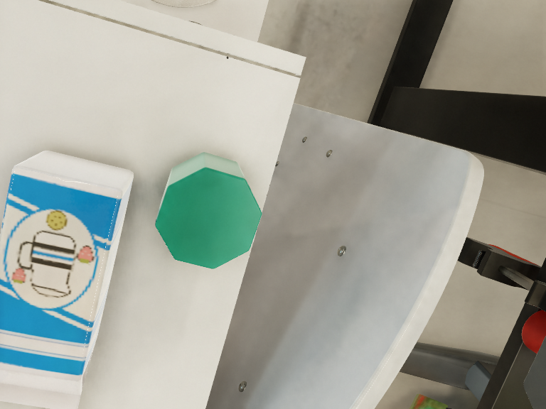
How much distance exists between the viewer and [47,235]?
0.615ft

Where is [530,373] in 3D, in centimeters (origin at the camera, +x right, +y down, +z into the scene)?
(4.0, 2.7, 8.2)

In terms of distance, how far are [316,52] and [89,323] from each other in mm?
917

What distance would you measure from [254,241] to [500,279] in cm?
20.8

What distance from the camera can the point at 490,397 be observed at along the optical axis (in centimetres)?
42.2

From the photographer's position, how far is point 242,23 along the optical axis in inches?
22.72

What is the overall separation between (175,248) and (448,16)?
102.3 centimetres

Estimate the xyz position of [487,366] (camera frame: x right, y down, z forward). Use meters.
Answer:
(0.489, 0.369, 1.194)

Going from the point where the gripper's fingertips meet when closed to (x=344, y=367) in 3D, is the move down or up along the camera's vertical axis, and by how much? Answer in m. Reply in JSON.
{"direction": "down", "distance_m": 0.059}

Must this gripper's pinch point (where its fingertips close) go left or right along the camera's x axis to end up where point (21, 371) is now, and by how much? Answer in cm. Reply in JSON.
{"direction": "left", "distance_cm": 9.3}

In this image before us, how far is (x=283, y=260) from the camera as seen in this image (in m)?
0.373

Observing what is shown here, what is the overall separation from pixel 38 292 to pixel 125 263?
0.157 ft

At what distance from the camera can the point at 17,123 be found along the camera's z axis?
215 mm

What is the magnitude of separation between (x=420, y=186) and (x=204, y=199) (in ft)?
0.395

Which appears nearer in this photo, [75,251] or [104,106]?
[75,251]

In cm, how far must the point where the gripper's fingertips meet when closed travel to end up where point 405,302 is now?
14.3

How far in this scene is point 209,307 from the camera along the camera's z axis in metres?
0.246

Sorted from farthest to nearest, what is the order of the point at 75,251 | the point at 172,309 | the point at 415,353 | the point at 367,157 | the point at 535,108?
the point at 415,353 > the point at 535,108 > the point at 367,157 > the point at 172,309 > the point at 75,251

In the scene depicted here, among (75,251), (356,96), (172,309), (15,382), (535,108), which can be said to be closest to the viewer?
(75,251)

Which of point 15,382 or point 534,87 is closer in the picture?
point 15,382

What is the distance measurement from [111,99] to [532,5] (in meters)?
1.107

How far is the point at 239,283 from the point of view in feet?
0.805

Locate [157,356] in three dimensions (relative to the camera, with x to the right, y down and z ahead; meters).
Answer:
(-0.055, 0.072, 0.248)

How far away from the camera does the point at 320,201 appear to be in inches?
14.73

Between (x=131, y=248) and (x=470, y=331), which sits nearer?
(x=131, y=248)

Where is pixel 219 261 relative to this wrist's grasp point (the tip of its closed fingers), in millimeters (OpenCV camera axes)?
(-18, 9, 110)

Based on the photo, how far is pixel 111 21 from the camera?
21.1 cm
